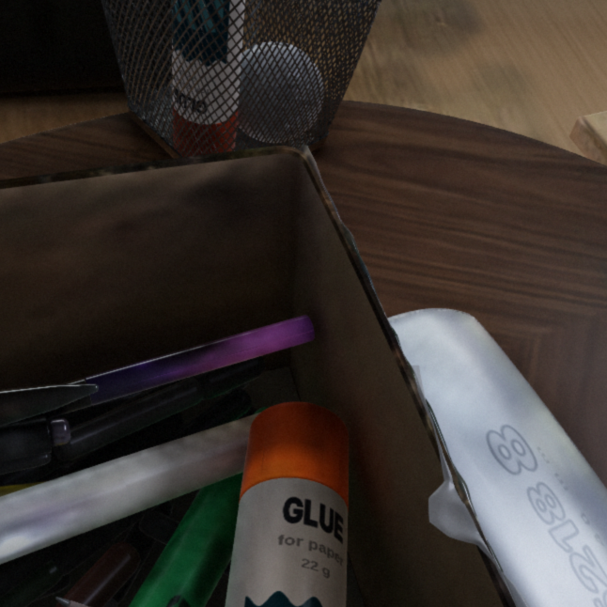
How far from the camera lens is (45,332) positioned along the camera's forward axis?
0.23 m

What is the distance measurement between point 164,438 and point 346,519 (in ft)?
0.24

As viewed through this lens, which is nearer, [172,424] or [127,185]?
[127,185]

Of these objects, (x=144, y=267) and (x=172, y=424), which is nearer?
(x=144, y=267)

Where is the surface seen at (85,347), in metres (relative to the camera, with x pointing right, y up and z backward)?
(-0.065, -0.013, -0.244)

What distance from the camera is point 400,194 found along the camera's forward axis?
0.36 metres

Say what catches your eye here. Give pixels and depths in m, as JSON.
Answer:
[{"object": "white marker", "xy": [3, 536], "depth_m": 0.184}, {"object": "mesh pen holder", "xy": [146, 115], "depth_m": 0.348}, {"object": "dark ballpoint pen", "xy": [56, 431], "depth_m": 0.200}, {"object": "glue stick", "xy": [279, 574], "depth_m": 0.173}, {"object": "dark grey pointed rod", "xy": [30, 404], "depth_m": 0.194}]

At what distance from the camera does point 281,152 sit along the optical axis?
0.20 m

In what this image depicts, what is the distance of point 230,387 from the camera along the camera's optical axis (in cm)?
24.9

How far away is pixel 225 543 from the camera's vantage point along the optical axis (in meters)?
0.21

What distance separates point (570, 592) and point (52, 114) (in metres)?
1.69

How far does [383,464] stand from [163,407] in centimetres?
7.1

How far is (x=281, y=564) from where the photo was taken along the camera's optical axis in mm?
174

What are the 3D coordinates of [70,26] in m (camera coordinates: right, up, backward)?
(-0.465, 0.552, -1.619)

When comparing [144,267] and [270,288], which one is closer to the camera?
[144,267]

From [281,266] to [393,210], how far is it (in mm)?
122

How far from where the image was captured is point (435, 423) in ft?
0.53

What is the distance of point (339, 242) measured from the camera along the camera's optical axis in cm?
19.1
